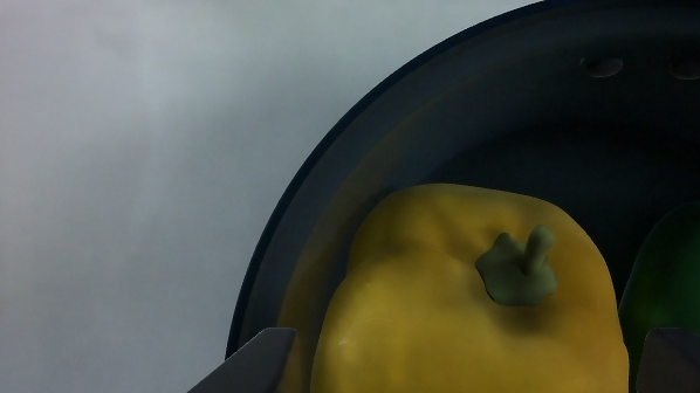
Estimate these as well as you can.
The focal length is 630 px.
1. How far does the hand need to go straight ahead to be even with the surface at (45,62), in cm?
16.5
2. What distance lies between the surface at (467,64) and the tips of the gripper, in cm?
7.2
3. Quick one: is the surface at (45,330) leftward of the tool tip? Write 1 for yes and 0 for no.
1
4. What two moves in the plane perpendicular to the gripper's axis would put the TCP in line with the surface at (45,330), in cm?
left: 12.9, then down: 7.1
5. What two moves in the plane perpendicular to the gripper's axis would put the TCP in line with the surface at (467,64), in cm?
right: 0.7, then up: 2.8
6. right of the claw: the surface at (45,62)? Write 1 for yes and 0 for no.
0
